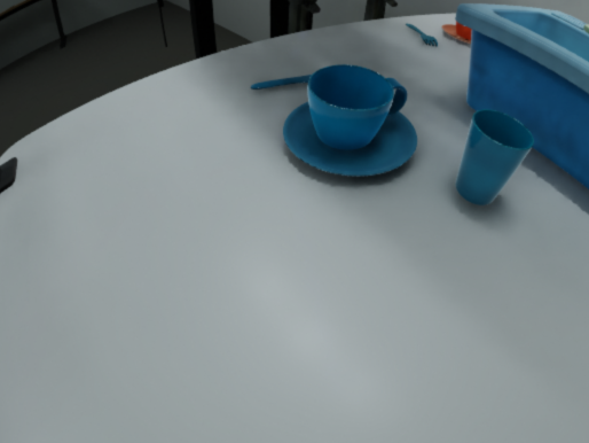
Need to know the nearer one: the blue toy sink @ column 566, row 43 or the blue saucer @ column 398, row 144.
blue saucer
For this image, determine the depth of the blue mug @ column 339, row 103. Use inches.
9.1
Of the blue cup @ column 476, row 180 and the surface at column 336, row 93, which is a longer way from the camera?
surface at column 336, row 93
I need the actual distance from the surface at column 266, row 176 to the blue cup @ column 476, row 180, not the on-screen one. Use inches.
5.3
